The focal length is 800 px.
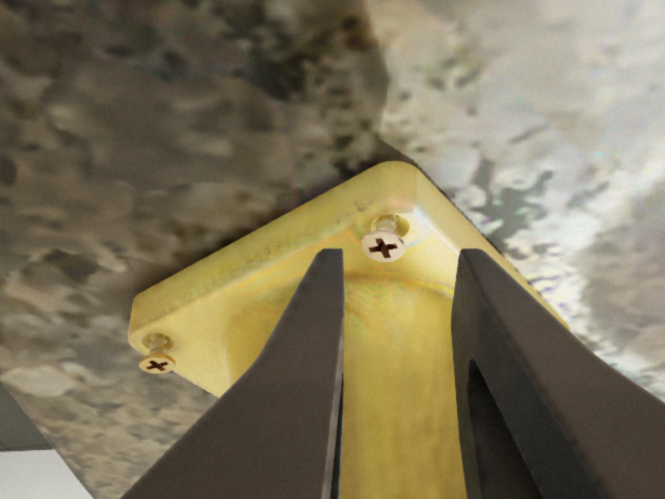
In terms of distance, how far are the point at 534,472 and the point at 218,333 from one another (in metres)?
0.08

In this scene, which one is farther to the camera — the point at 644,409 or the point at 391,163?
the point at 391,163

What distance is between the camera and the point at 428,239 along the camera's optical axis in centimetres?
12.2

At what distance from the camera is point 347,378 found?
0.12 m

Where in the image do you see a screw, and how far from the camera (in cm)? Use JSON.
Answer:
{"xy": [392, 247], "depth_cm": 11.7}

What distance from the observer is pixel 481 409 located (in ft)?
0.32

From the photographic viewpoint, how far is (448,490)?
117 mm

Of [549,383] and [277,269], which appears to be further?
[277,269]

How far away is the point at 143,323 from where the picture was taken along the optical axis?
0.14 m

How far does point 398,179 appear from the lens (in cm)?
11.9

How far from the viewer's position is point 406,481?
4.56 inches

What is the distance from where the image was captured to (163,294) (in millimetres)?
142

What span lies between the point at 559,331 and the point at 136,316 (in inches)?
3.41

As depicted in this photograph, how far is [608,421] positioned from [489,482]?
0.03m

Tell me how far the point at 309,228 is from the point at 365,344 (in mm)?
20

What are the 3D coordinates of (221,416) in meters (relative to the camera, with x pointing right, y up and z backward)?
(-0.009, -0.013, -0.064)

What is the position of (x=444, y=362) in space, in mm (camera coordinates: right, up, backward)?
(18, -18, -127)
